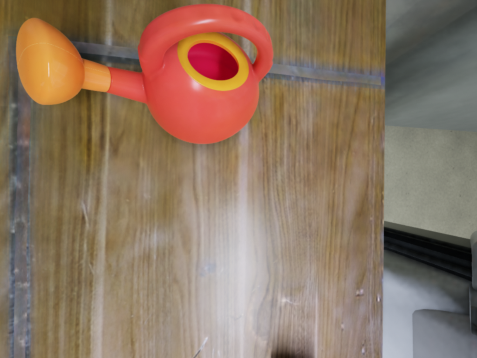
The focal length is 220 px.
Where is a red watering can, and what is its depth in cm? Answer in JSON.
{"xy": [196, 79], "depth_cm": 18.7}
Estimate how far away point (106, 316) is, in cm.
26.2
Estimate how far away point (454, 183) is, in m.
1.416
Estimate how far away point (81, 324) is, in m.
0.257
